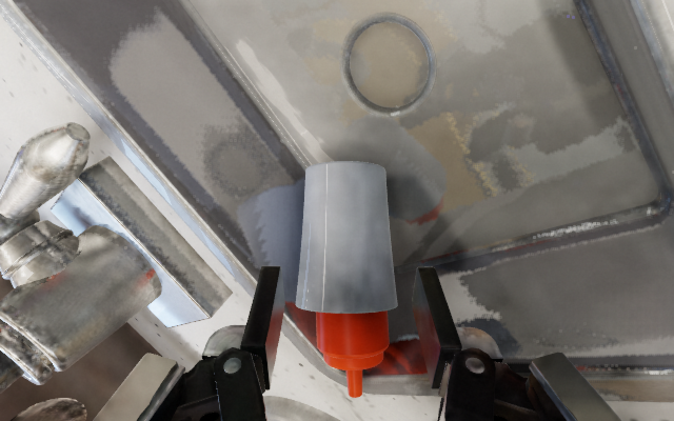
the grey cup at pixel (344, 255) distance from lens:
16.1 cm
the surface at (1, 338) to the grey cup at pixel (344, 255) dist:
13.0 cm
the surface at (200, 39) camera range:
18.9 cm
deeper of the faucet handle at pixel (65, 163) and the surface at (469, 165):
The surface at (469, 165)
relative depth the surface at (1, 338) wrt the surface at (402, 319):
-6.0 cm
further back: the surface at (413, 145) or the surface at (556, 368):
The surface at (413, 145)
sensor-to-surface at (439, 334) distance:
11.2 cm
